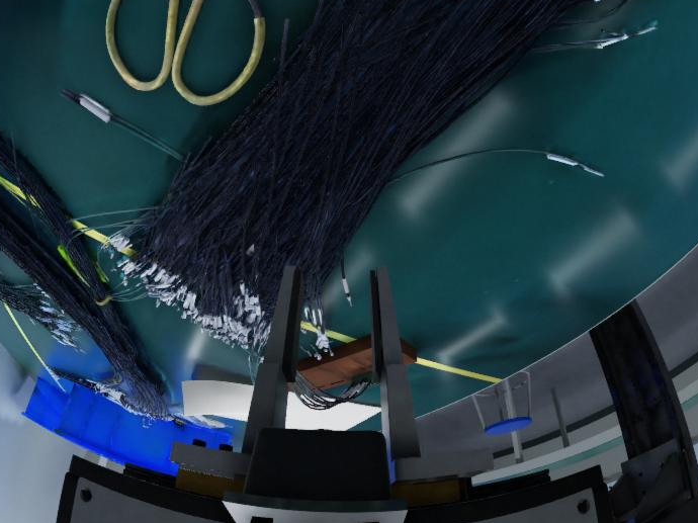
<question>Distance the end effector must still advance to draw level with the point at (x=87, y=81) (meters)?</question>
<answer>0.066m</answer>
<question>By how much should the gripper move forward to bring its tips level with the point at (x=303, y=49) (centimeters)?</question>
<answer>4.5cm</answer>
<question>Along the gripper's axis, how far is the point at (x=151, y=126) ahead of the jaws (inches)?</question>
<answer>2.6in</answer>
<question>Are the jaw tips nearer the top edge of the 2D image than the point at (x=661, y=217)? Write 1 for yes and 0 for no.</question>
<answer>0</answer>
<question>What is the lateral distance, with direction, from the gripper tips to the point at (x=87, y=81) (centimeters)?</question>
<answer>left 14.1cm</answer>
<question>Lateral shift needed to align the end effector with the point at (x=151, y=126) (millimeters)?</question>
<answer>left 104mm</answer>
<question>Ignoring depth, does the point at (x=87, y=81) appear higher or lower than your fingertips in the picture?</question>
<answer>higher</answer>
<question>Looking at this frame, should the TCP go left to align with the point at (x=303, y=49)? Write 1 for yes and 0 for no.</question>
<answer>1</answer>
